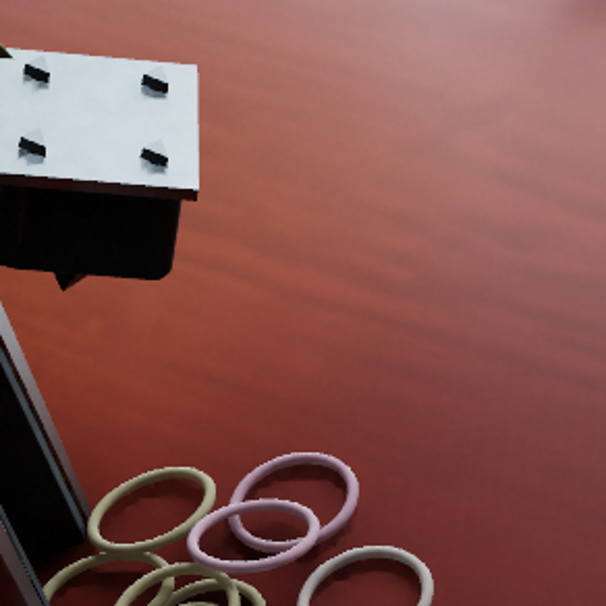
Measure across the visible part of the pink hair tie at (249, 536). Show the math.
True size: about 2.0 cm
Edge pixels: (188, 536), (317, 536)
Size in pixels = 317 - 188 = 129 px
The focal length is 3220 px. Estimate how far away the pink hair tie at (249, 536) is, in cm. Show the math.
Depth = focal length * true size / size in pixels = 3220 * 2.0 / 129 = 49.9 cm
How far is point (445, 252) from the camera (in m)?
0.527
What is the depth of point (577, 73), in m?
0.554
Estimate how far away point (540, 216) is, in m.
0.528
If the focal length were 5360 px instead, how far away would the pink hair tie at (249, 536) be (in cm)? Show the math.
Depth = focal length * true size / size in pixels = 5360 * 2.0 / 129 = 83.1 cm
